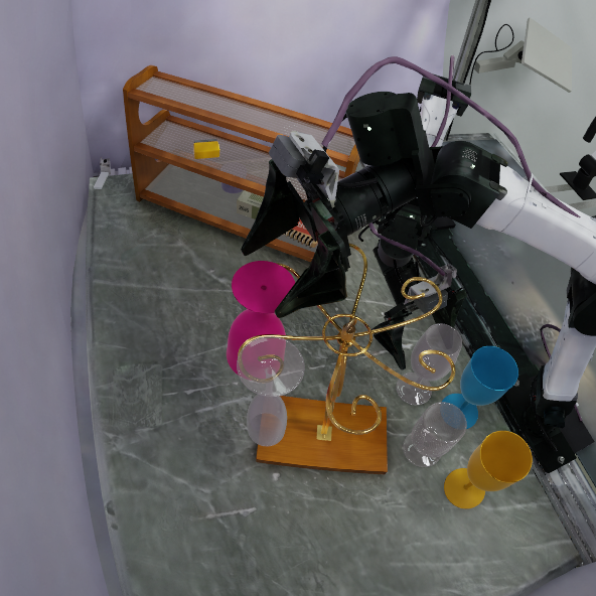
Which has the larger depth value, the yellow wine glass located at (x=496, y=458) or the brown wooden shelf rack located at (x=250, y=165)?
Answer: brown wooden shelf rack
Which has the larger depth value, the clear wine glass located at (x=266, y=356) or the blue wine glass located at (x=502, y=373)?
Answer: blue wine glass
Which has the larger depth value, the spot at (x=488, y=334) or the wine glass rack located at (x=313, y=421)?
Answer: spot at (x=488, y=334)
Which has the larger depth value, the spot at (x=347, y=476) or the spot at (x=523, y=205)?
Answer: spot at (x=347, y=476)
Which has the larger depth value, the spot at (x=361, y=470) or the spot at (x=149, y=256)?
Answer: spot at (x=149, y=256)
